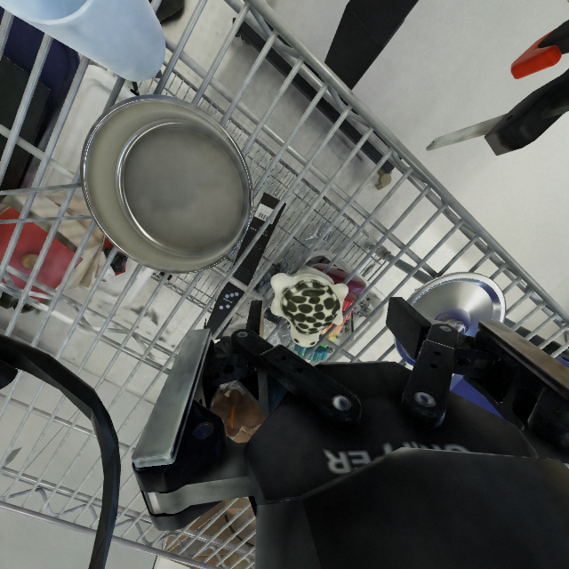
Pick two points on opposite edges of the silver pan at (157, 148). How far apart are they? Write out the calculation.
True size ~ 8.8 cm
Opposite edges: (113, 245), (159, 94)
Size in pixels = sqrt((159 - 113)**2 + (245 - 94)**2) = 158 px
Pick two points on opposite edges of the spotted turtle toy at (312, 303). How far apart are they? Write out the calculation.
True size ~ 4.9 cm
Opposite edges: (289, 274), (329, 325)
Size in pixels = sqrt((329 - 289)**2 + (325 - 274)**2) = 65 px
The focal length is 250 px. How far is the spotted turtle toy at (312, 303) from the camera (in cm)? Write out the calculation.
Depth = focal length * true size / size in pixels = 250 * 4.9 / 65 = 18.8 cm
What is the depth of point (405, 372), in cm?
9.5
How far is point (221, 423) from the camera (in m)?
0.073
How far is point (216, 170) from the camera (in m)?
0.165
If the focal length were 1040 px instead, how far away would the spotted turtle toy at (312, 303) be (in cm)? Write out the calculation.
Depth = focal length * true size / size in pixels = 1040 * 4.9 / 65 = 78.4 cm
